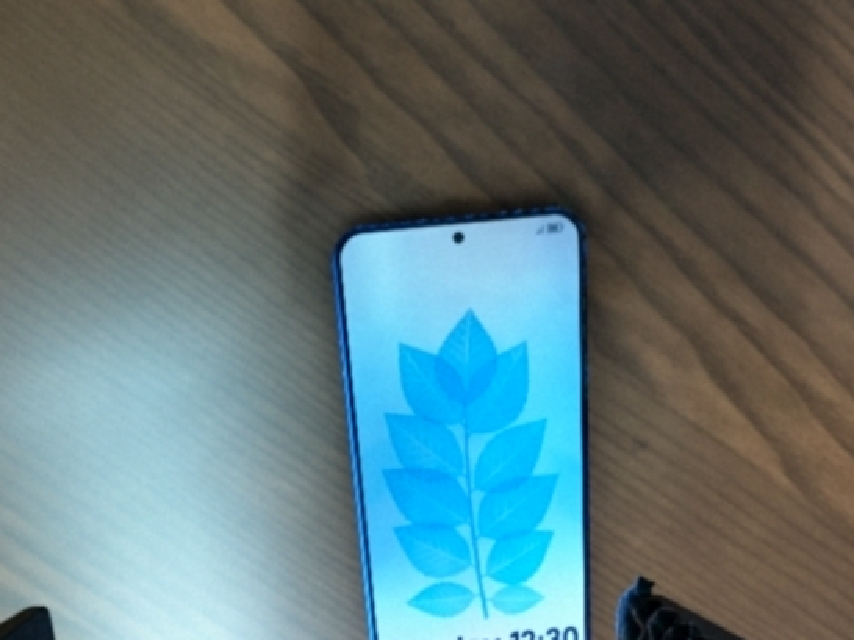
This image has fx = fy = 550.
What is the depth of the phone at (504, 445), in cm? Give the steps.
Actual size ≈ 7.6 cm
Edges: (352, 460), (588, 437)
Apparent size = sqrt((588 - 352)^2 + (460 - 437)^2) = 237 px
Distance = focal length * actual size / apparent size = 550 * 7.6 / 237 = 17.6 cm
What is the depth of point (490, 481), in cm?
17.9
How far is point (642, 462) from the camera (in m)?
0.190
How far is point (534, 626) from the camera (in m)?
0.190
